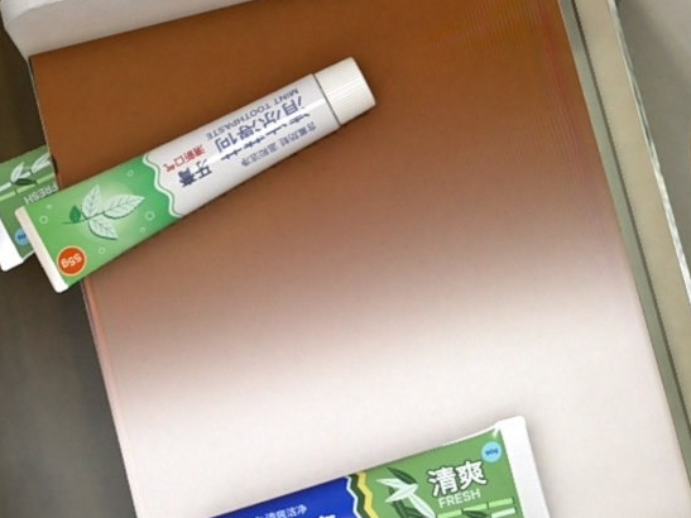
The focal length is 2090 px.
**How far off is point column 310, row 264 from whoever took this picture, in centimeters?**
about 95.9 centimeters

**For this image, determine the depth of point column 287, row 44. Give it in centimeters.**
about 97.1 centimeters

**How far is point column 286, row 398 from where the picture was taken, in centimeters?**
about 95.2 centimeters

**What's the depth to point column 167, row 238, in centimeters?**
about 96.0 centimeters

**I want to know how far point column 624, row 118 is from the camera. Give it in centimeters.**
about 92.2 centimeters

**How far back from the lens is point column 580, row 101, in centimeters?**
about 96.8 centimeters

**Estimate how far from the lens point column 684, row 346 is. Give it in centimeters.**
about 91.9 centimeters

